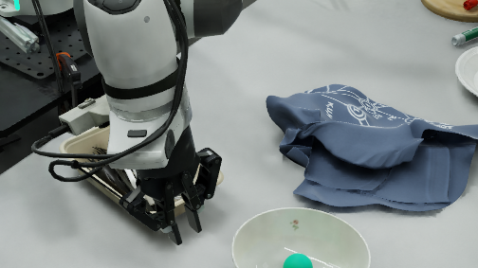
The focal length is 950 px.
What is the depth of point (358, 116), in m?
1.526
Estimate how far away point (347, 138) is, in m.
1.436
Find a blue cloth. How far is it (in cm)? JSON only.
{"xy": [370, 168], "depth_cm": 142.7}
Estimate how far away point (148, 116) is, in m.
1.018
